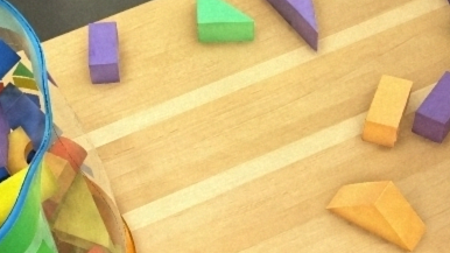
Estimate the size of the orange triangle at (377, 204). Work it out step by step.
Actual span: about 10.2 cm
Edges: (341, 186), (426, 229)
Span in the image = sqrt((426 - 341)^2 + (229 - 186)^2) = 95 px
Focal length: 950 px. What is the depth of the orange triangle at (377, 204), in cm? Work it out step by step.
Depth = focal length * actual span / span in the image = 950 * 10.2 / 95 = 102.0 cm
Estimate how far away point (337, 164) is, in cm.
111.3
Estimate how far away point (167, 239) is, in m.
1.08
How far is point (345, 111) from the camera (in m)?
1.16
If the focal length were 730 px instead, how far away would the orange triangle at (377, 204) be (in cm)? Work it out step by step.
Depth = focal length * actual span / span in the image = 730 * 10.2 / 95 = 78.4 cm
